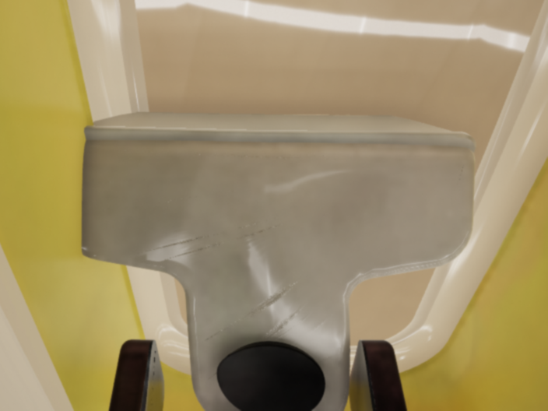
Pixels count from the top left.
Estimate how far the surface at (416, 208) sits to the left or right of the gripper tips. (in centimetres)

right: 3.3 cm

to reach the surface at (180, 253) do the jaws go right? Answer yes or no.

no

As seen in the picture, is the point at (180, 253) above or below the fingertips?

above

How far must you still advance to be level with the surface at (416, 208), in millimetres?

14 mm

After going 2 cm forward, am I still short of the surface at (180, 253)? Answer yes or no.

no

